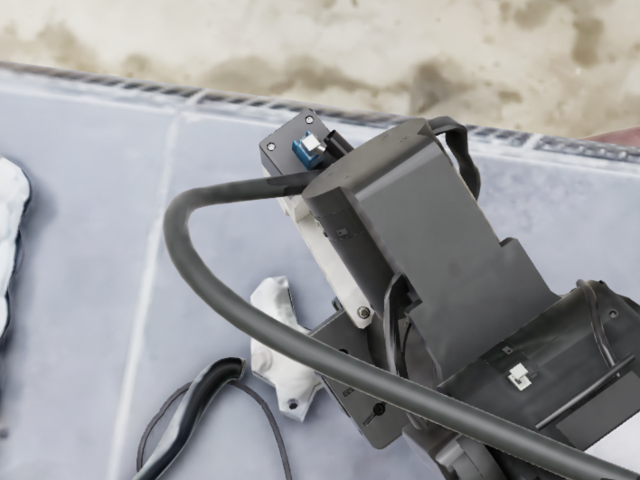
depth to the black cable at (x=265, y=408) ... 80.6 cm
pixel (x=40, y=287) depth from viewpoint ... 83.1 cm
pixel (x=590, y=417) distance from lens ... 45.4 cm
